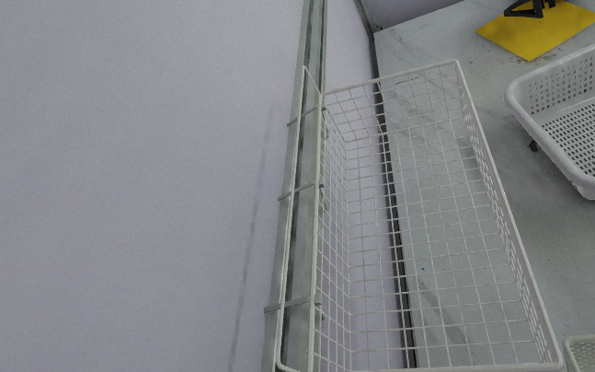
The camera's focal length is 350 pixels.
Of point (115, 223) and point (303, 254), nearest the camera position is point (115, 223).
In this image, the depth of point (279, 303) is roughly 27.8 centimeters.
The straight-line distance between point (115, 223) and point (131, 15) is 12.6 centimeters.
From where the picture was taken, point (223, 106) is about 28.7 centimeters away.
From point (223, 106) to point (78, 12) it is 11.5 centimeters.
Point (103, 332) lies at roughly 17.0 centimeters from the camera.
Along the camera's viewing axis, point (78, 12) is 18.9 centimeters out.
